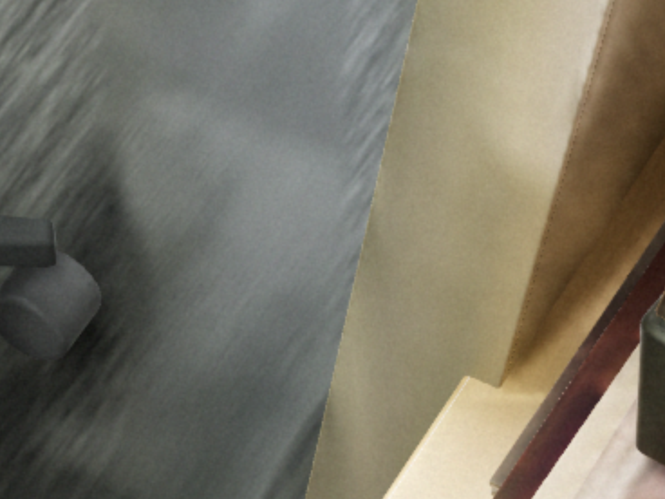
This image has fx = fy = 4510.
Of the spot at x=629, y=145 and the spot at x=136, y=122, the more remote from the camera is the spot at x=136, y=122.
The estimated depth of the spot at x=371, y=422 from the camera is 1.78m.
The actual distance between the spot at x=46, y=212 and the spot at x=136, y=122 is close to 0.10m.
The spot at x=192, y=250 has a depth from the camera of 2.95m.
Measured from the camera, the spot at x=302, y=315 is 2.92m away.
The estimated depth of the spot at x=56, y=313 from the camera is 2.86m.
